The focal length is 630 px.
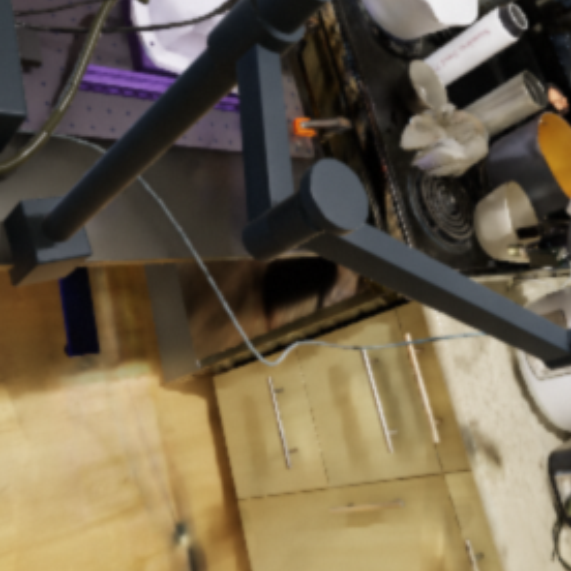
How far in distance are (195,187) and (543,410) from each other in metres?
0.77

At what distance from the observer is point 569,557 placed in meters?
1.13

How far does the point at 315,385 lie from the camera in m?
1.41

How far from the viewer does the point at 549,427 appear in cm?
122.0

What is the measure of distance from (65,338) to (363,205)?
139.7 centimetres

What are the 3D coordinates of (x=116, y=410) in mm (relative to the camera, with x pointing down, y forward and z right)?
(300, 1617, -411)

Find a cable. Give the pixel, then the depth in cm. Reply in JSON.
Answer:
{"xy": [21, 158], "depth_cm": 67.5}

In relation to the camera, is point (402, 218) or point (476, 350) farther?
point (476, 350)

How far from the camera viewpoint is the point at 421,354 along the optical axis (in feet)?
3.89

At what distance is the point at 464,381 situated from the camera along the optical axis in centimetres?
110.1

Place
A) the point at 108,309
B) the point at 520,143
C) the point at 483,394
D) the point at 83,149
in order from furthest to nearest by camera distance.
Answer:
the point at 108,309 > the point at 520,143 > the point at 483,394 > the point at 83,149

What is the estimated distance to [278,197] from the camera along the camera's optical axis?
1.155 ft

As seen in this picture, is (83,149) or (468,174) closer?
(83,149)

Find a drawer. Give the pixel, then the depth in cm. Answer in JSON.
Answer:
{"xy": [257, 410], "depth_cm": 156.8}

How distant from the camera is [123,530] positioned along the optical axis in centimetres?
154.7

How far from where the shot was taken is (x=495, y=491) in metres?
1.06

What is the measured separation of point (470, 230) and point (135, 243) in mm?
658

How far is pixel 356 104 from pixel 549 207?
1.422 feet

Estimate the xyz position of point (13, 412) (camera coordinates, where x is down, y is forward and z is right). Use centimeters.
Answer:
(27.5, 147.0, -60.0)
